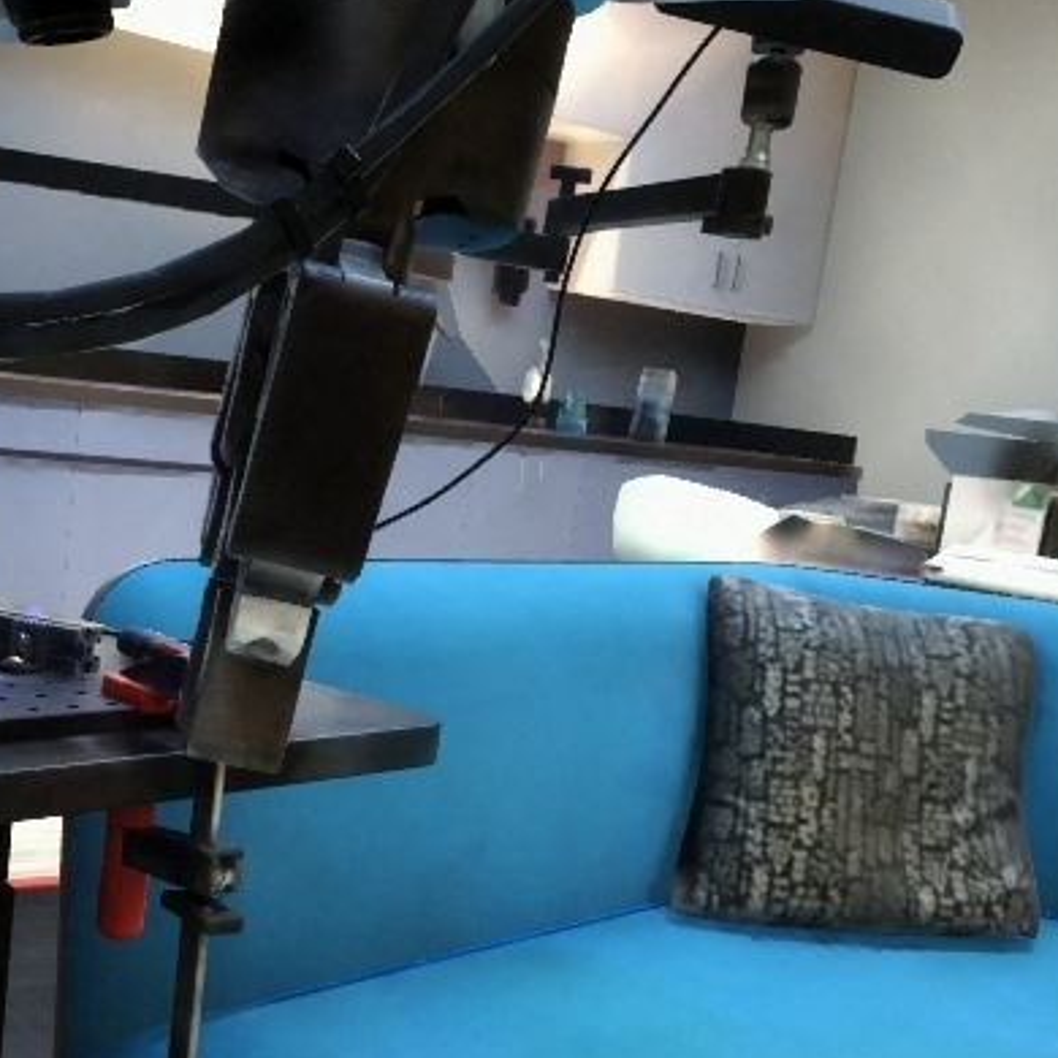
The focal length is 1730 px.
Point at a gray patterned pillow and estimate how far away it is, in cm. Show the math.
Pixel: (853, 823)
Edges: (702, 745), (1022, 785)
Size in the image = sqrt((1022 - 702)^2 + (785 - 745)^2) = 322 px
Physical size: about 34.2 cm
Depth = focal length * physical size / size in the image = 1730 * 34.2 / 322 = 183.7 cm
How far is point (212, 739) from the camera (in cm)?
36.8
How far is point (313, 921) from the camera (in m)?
1.40
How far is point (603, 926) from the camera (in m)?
1.67
